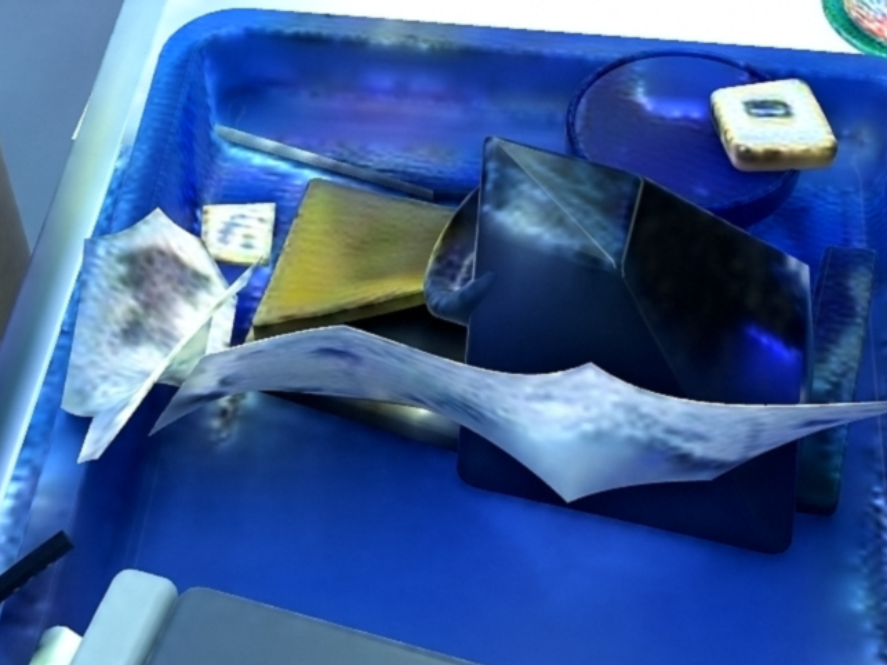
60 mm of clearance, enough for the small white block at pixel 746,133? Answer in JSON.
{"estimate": true}
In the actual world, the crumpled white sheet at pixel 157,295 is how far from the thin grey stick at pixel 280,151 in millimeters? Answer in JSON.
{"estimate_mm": 85}
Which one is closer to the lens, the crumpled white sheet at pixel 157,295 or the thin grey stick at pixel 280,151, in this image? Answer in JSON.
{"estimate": "crumpled white sheet"}
